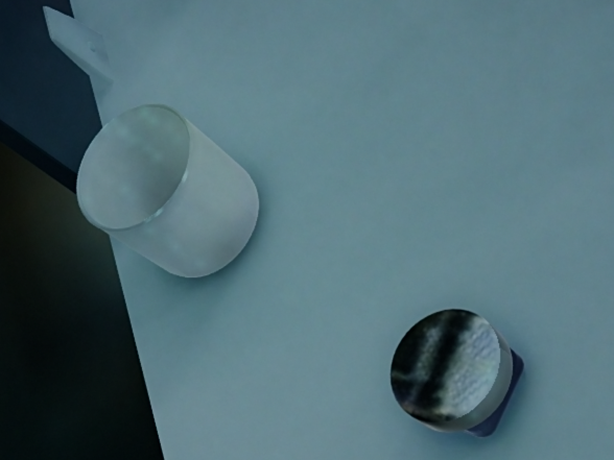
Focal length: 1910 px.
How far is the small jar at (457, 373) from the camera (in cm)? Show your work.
True span ~ 6.3 cm
Edges: (399, 344), (509, 399)
Span in pixels = sqrt((509 - 399)**2 + (399 - 344)**2) = 123 px
Distance from the camera = focal length * true span / span in pixels = 1910 * 6.3 / 123 = 97.8 cm
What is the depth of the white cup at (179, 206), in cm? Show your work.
True span ~ 10.7 cm
Edges: (97, 134), (235, 255)
Span in pixels = sqrt((235 - 97)**2 + (255 - 134)**2) = 184 px
Distance from the camera = focal length * true span / span in pixels = 1910 * 10.7 / 184 = 111.1 cm
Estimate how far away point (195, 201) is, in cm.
107.0
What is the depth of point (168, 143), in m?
1.132
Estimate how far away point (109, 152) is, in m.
1.119
